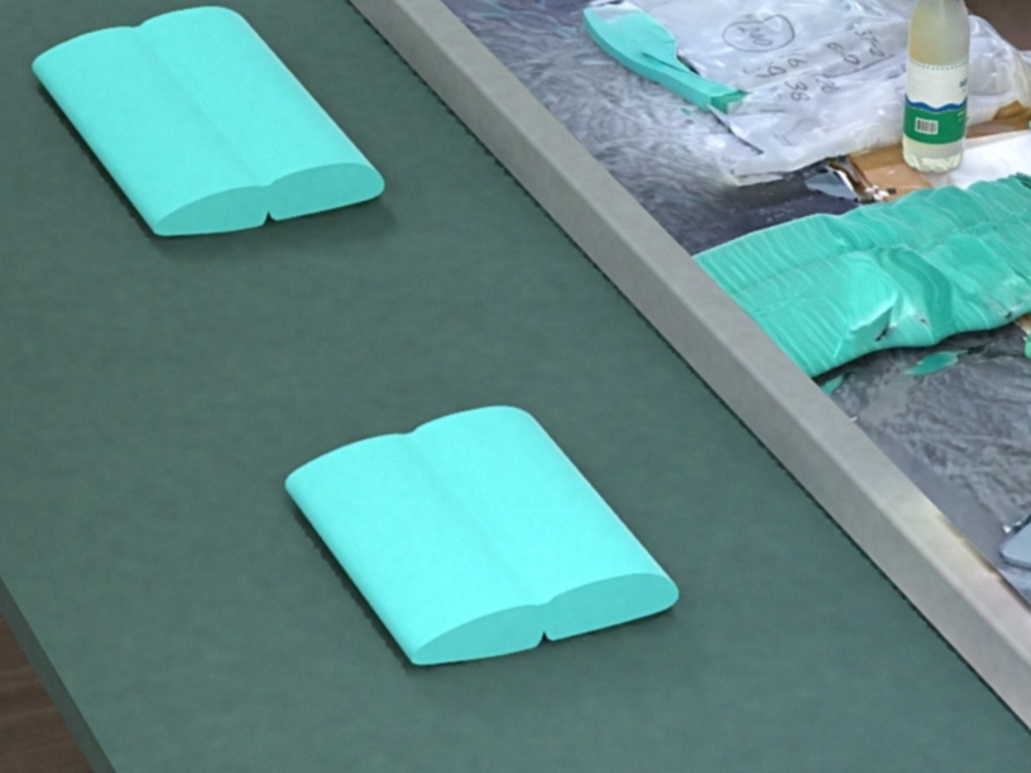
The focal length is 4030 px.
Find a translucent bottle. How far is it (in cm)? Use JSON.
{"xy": [934, 148], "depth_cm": 415.5}
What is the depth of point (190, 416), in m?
3.722
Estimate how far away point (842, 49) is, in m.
4.419
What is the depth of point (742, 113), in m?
4.286
